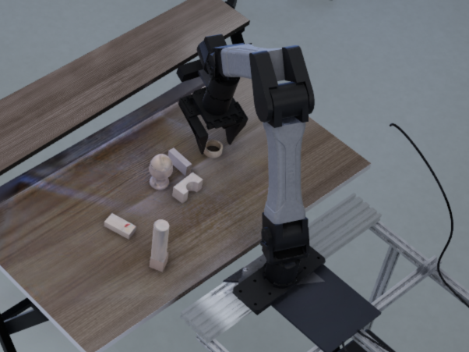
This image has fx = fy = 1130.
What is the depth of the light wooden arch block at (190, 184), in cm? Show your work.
Physical span ≈ 6.8 cm
Edges: (174, 197), (200, 177)
Span in pixels = √((200 − 174)² + (197 − 177)²) = 33 px
Depth = focal length × physical span / span in pixels = 1130 × 6.8 / 33 = 232.8 cm
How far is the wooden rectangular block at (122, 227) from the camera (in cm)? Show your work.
Physical span ≈ 6.3 cm
Edges: (106, 218), (133, 233)
Span in pixels = √((133 − 106)² + (233 − 218)²) = 31 px
Depth = focal length × physical span / span in pixels = 1130 × 6.3 / 31 = 229.6 cm
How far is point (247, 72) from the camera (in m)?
2.11
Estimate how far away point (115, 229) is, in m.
2.31
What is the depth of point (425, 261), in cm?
231.4
